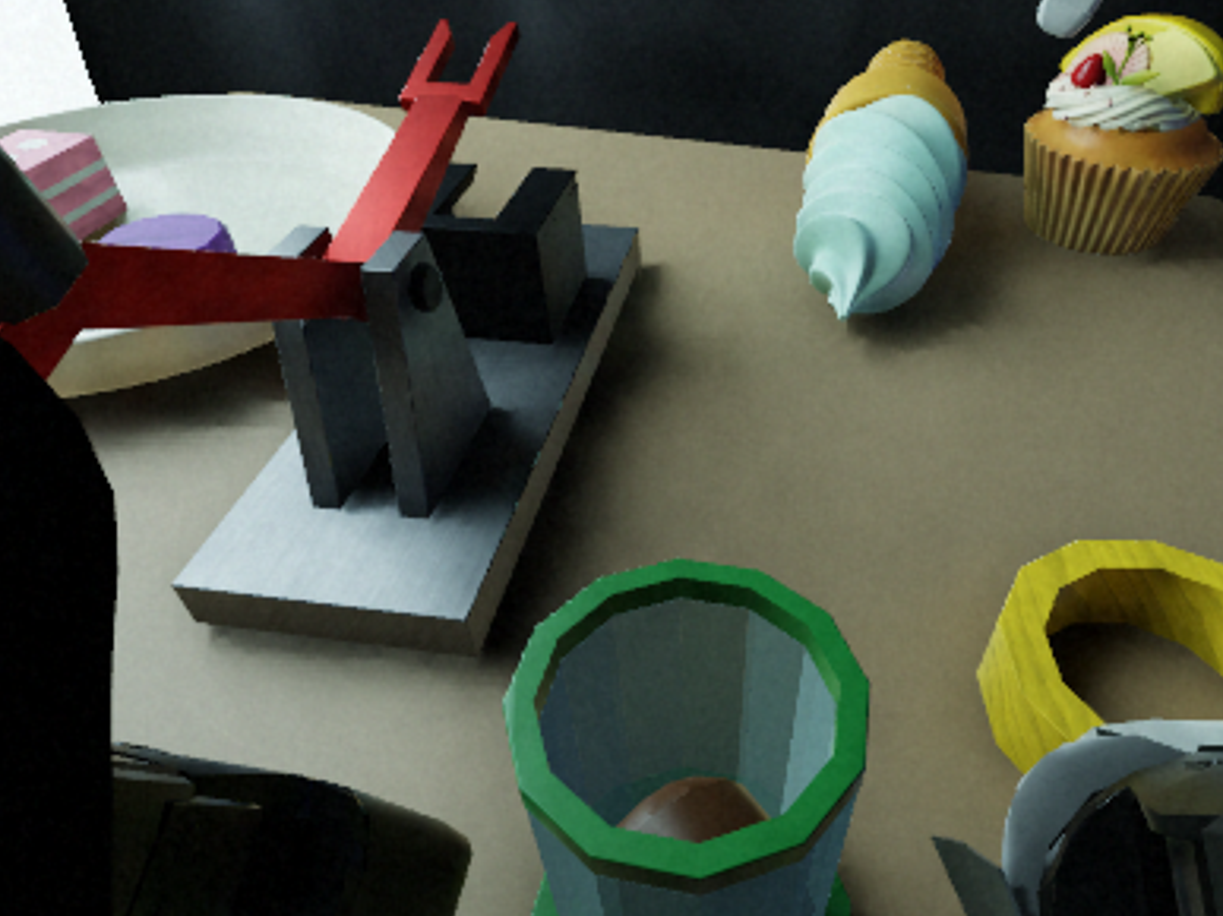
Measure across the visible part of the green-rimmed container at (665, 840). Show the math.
Actual span ≈ 3.2 cm
Edges: (538, 840), (842, 840)
Apparent span = 842 - 538 = 304 px
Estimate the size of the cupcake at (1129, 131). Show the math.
Actual span ≈ 7.9 cm
Edges: (1129, 16), (1129, 255)
Apparent span = 255 - 16 = 239 px
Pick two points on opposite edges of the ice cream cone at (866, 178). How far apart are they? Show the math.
Actual span ≈ 5.3 cm
Edges: (806, 169), (963, 194)
Apparent span = √((963 - 806)² + (194 - 169)²) = 159 px
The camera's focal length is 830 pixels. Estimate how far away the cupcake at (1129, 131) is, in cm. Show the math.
Distance = focal length · actual span / apparent span = 830 · 7.9 / 239 = 27.4 cm
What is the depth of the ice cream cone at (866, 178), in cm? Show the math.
Distance = focal length · actual span / apparent span = 830 · 5.3 / 159 = 27.7 cm
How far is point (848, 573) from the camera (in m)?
0.19
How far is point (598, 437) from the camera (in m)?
0.23
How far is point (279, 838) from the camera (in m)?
0.07
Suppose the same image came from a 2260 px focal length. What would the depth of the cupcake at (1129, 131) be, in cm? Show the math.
Distance = focal length · actual span / apparent span = 2260 · 7.9 / 239 = 74.7 cm
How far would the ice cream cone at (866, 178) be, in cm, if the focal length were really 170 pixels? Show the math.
Distance = focal length · actual span / apparent span = 170 · 5.3 / 159 = 5.7 cm
